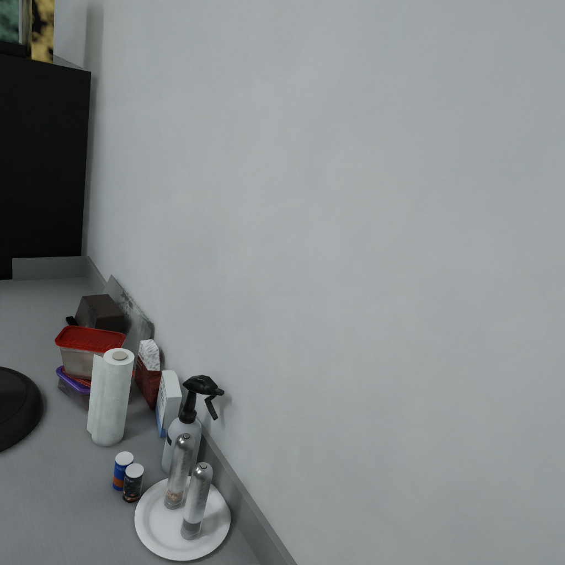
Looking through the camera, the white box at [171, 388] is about 1.265m away.
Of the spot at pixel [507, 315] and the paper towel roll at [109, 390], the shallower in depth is the spot at pixel [507, 315].
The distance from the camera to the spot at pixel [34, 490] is 1.075m.
